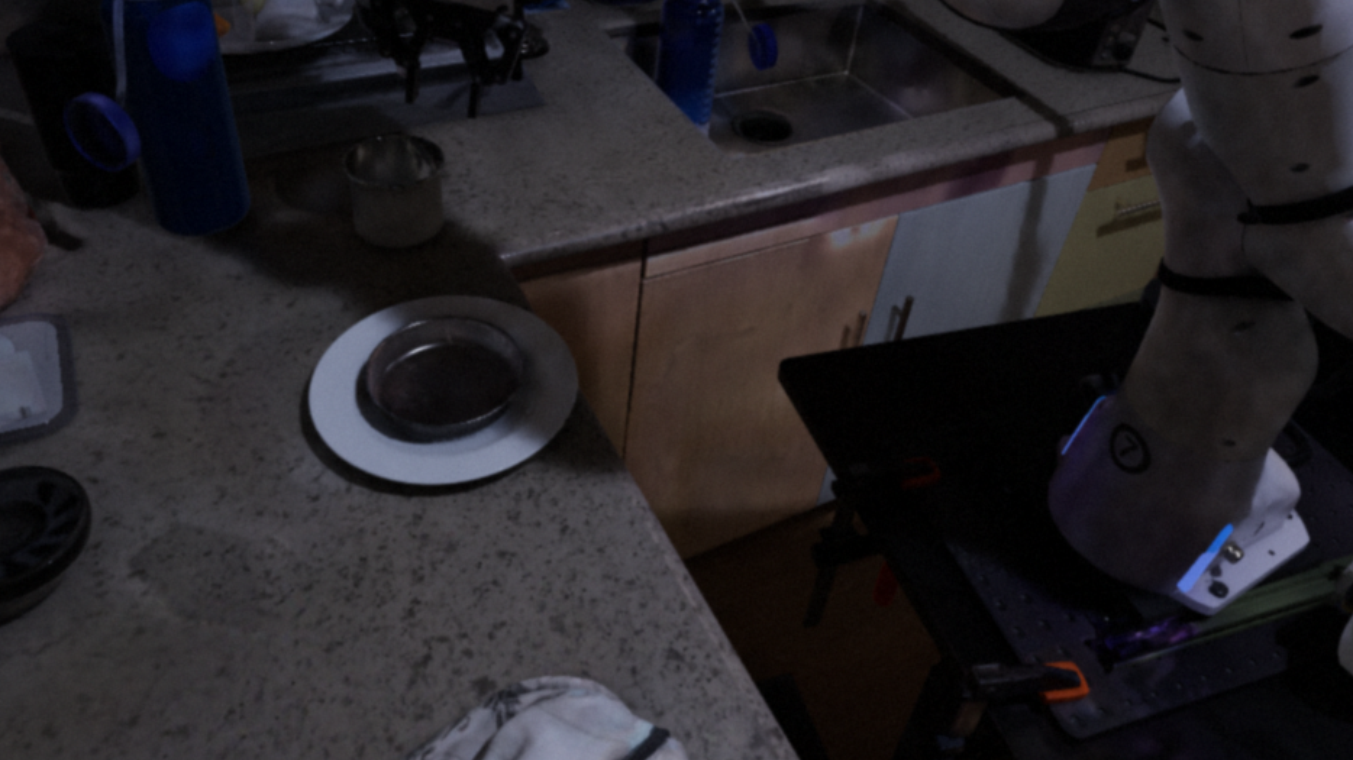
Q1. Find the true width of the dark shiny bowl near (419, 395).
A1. 132 mm.

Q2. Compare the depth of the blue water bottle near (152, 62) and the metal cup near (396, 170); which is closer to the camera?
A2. The blue water bottle.

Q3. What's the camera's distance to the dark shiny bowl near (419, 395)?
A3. 821 mm.

